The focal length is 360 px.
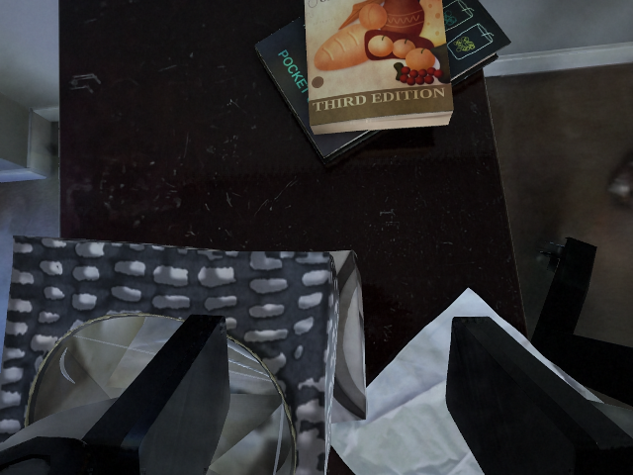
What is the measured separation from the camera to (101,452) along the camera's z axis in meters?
0.039

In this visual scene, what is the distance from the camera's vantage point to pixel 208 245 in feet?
1.273

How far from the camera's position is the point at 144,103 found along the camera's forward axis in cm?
41.5

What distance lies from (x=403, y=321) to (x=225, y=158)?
0.843 ft

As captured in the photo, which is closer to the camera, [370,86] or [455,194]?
[370,86]

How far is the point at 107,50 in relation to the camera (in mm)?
428

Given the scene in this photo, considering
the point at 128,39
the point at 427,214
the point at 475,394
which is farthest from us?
the point at 128,39

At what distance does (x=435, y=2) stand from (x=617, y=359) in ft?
2.429

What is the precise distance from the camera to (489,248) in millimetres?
363

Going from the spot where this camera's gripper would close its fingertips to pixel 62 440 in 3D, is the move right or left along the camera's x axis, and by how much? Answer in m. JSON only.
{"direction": "left", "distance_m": 0.030}

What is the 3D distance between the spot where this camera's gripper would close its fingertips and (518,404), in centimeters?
3.8

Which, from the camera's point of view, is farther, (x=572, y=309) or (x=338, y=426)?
(x=572, y=309)

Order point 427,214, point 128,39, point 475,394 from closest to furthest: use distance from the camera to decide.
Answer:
point 475,394 < point 427,214 < point 128,39

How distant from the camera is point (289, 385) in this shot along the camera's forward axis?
4.36 inches

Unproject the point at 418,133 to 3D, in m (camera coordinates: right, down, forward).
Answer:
(0.109, -0.111, 0.383)

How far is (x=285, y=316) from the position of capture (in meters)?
0.113

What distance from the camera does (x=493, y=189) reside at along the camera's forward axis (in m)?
0.370

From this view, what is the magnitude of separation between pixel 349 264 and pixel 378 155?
182 mm

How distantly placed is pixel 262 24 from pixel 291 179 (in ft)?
0.616

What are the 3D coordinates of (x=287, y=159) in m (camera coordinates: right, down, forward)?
(-0.032, -0.085, 0.392)

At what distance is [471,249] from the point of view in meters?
0.364

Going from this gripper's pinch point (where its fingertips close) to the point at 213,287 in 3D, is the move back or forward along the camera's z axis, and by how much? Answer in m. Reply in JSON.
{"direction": "forward", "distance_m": 0.035}

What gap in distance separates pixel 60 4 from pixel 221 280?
0.525m

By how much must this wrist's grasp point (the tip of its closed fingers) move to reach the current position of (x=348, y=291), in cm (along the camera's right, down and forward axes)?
(1.7, 1.0, 15.9)

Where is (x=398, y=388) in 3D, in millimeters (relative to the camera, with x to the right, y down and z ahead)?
(79, 146, 349)

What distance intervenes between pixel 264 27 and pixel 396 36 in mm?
163

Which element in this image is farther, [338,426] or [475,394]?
[338,426]
